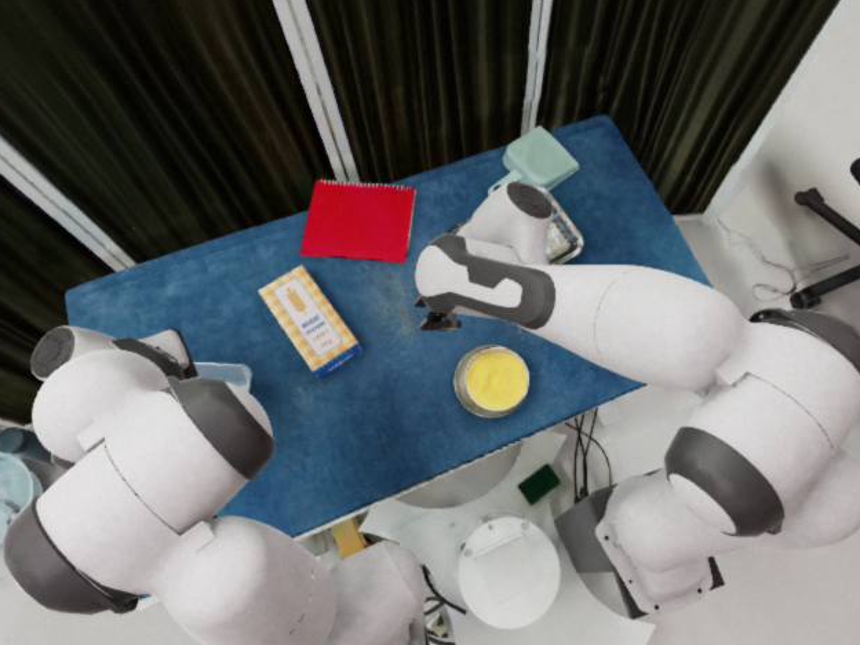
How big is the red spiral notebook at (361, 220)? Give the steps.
True size ~ 21.8 cm
Endpoints: (307, 217), (411, 224)
Size in pixels = sqrt((411 - 307)**2 + (224 - 217)**2) = 104 px
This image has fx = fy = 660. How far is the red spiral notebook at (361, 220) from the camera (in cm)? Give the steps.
Distance = focal length * true size / size in pixels = 660 * 21.8 / 104 = 138.3 cm
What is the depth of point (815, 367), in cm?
54.9
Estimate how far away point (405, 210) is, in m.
1.410
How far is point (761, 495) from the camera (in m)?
0.515
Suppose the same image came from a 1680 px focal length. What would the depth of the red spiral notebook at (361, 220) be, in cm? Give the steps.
Distance = focal length * true size / size in pixels = 1680 * 21.8 / 104 = 352.2 cm
